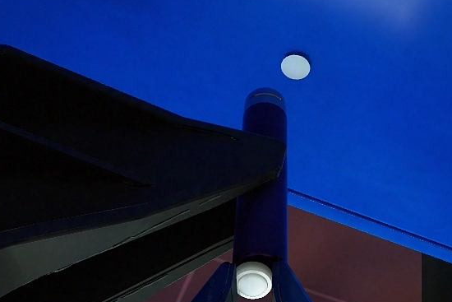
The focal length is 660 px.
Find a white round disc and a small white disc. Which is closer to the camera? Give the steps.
White round disc: pixel (260, 285), depth ≈ 14.9 cm
Small white disc: pixel (296, 70), depth ≈ 27.2 cm
Depths: 14.9 < 27.2
Closer to the camera: white round disc
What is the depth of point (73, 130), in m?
0.167
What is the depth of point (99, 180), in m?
0.155
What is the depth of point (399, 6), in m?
0.247
